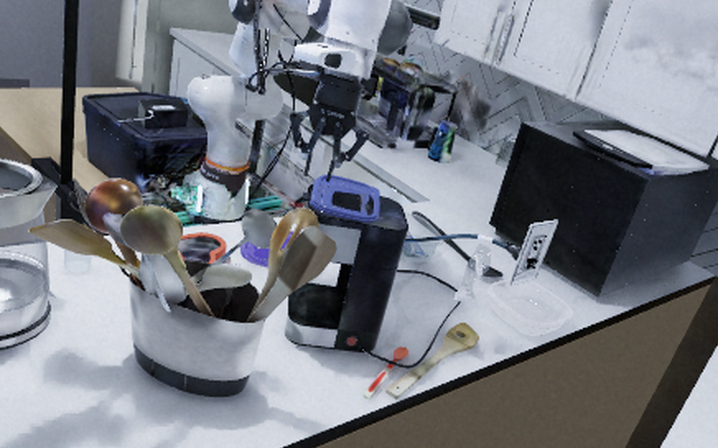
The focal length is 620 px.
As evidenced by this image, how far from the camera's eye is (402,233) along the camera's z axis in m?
1.01

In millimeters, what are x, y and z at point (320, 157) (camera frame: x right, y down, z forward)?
(-138, -245, 2302)

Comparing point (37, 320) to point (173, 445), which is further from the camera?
point (37, 320)

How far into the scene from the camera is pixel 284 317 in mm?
1160

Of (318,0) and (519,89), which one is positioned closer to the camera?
(318,0)

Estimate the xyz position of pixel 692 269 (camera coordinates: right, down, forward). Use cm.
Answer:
(102.1, 13.9, 181.7)

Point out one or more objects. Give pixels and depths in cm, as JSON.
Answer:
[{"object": "clear plastic container", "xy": [506, 298], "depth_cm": 139.5}, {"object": "wooden spoon", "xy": [284, 228], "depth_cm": 87.5}, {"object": "blue lid", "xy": [317, 203], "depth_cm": 100.4}, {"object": "coffee machine", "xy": [363, 295], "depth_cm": 105.1}]

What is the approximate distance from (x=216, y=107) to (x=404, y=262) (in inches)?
24.49

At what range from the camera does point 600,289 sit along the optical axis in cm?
146.2

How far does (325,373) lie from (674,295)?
43.78 inches

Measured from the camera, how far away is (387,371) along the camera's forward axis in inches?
41.80

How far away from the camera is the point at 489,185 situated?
82.61 inches

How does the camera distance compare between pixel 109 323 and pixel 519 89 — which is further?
pixel 519 89

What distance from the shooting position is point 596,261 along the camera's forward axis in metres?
1.46

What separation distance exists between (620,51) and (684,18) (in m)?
0.18

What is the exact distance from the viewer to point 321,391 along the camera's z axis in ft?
3.28

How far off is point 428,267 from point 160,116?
0.90 meters

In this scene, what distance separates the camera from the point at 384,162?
2067 mm
